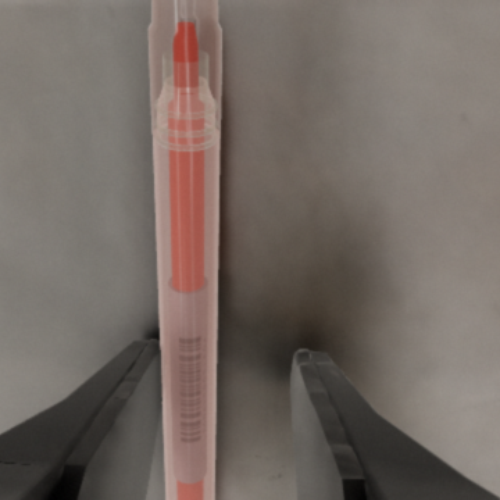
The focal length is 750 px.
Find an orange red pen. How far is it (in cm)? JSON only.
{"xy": [192, 432], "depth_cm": 14.8}
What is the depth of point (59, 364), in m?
0.152
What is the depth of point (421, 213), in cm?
13.5
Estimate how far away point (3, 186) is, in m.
0.131
